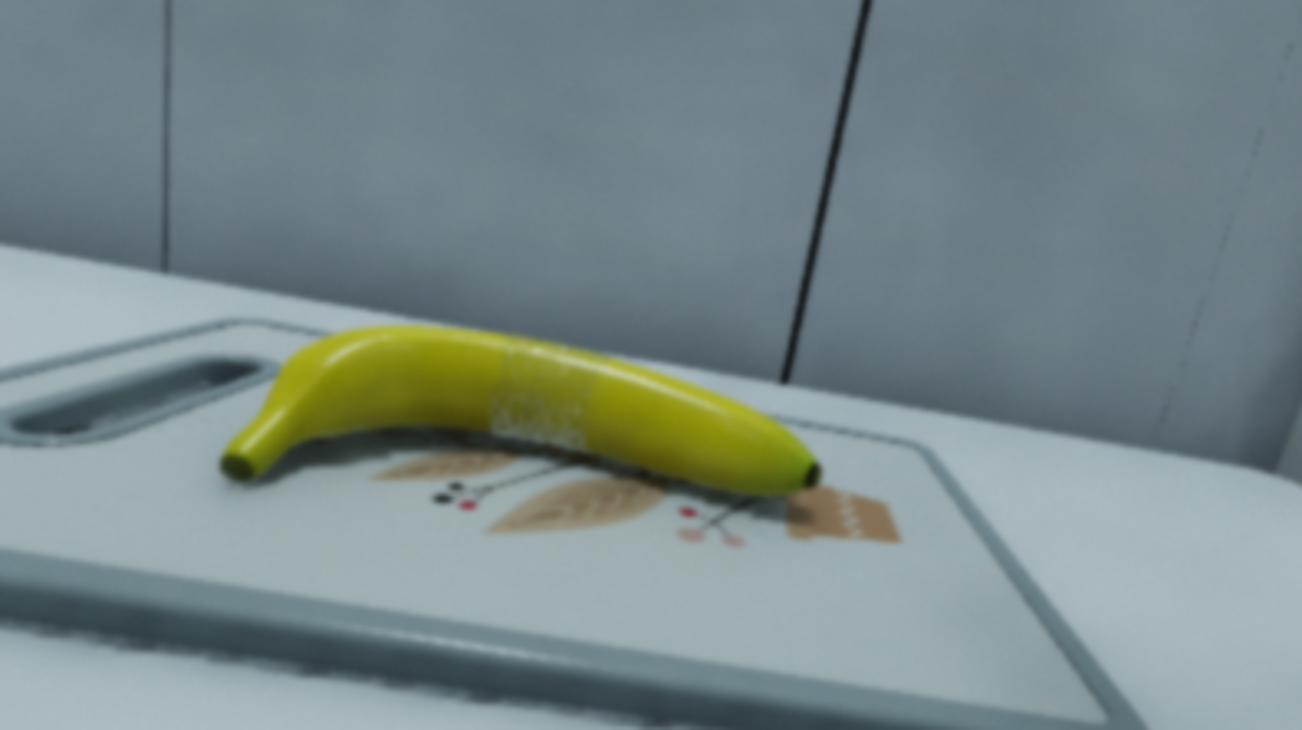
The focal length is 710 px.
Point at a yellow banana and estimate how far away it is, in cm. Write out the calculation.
Position in the image: (406, 383)
Opposite edges: (263, 402), (765, 415)
Apparent span = √((765 - 263)² + (415 - 402)²) = 502 px
Actual span ≈ 16.0 cm
Distance = focal length × actual span / apparent span = 710 × 16.0 / 502 = 22.6 cm
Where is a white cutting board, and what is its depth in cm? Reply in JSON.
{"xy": [662, 596], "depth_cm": 19.3}
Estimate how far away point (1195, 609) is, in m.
0.277
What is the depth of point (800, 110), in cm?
48.1
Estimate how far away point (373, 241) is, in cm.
48.2
